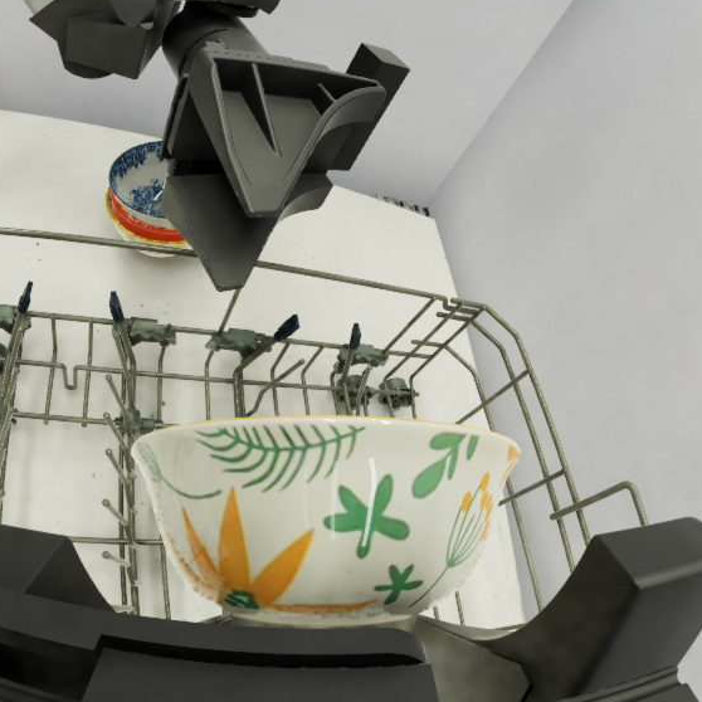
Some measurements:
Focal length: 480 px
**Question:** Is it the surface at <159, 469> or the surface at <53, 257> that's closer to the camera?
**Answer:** The surface at <159, 469> is closer to the camera.

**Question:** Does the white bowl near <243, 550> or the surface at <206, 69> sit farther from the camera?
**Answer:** That's the surface at <206, 69>.

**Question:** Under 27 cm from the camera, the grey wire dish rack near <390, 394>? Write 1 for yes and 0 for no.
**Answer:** 0

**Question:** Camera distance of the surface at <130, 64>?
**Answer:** 22.7 cm.

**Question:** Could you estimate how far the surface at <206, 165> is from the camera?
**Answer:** Looks like 24.8 cm.

